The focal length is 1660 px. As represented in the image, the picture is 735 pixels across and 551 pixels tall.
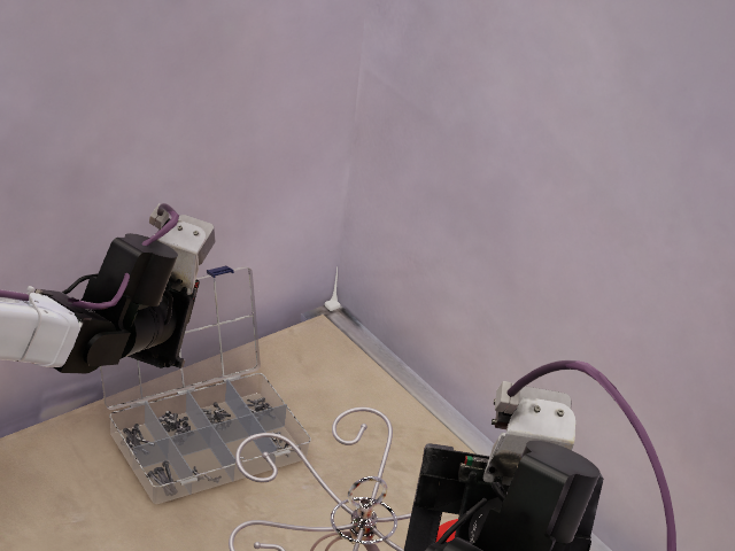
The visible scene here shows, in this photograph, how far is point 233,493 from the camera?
188.4 cm

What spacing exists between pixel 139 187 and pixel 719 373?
681 mm

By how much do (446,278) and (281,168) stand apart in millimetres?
240

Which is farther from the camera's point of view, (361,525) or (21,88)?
(21,88)

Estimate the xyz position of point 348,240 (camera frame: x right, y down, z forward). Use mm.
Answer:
(-24, -45, 2147)

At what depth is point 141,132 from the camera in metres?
1.850

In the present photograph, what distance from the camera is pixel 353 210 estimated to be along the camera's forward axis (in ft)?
6.950

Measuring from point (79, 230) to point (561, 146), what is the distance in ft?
1.788

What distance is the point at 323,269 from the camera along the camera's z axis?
7.105ft

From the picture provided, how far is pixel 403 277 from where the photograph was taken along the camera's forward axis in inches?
81.56

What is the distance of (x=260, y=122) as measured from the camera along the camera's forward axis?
195.6 cm

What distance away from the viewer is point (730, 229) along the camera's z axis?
63.01 inches

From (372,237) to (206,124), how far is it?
11.84 inches

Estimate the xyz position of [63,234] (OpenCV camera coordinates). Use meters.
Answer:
(-0.338, -0.045, 1.857)

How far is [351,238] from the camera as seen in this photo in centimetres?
213.9

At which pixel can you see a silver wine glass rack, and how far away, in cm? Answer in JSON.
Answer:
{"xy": [368, 517], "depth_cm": 140.8}

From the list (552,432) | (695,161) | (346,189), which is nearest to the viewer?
(552,432)

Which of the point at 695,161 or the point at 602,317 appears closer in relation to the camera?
the point at 695,161
